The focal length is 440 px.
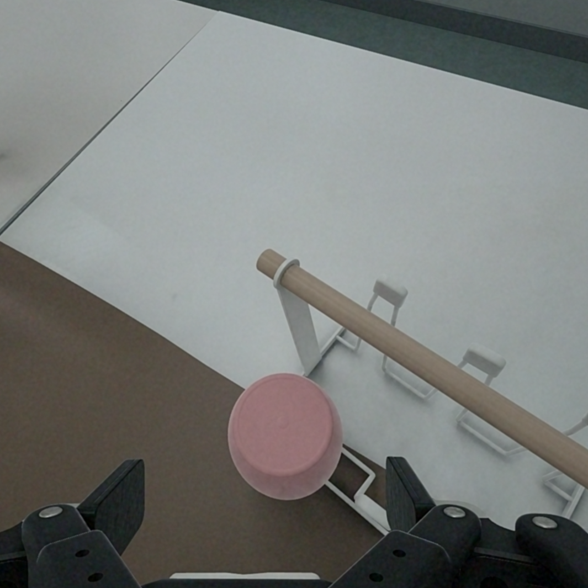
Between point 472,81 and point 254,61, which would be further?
point 254,61

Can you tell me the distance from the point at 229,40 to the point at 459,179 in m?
0.41

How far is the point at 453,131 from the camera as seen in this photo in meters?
0.53

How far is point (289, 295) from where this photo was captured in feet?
0.89

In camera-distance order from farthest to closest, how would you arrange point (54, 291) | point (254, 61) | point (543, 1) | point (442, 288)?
1. point (543, 1)
2. point (254, 61)
3. point (54, 291)
4. point (442, 288)

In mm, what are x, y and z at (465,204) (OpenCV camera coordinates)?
(185, -96, 479)

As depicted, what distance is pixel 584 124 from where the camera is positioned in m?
0.51

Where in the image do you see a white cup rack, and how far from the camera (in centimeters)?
(507,415), 19.9 centimeters

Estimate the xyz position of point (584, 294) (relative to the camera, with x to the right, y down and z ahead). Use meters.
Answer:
(0.272, 0.000, 0.416)

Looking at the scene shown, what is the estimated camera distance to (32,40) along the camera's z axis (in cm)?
72.0

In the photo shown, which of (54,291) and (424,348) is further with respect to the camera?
(54,291)

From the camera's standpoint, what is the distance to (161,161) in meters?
0.56

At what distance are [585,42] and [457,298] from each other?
5.551 ft

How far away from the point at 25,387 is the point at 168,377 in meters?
0.14

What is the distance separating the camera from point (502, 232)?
45.7 cm

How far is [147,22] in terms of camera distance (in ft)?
2.33

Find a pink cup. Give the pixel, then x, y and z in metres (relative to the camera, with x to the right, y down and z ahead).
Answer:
(281, 456), at (-0.006, 0.083, 0.227)

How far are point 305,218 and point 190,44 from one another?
38.0 centimetres

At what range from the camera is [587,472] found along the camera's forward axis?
186 millimetres
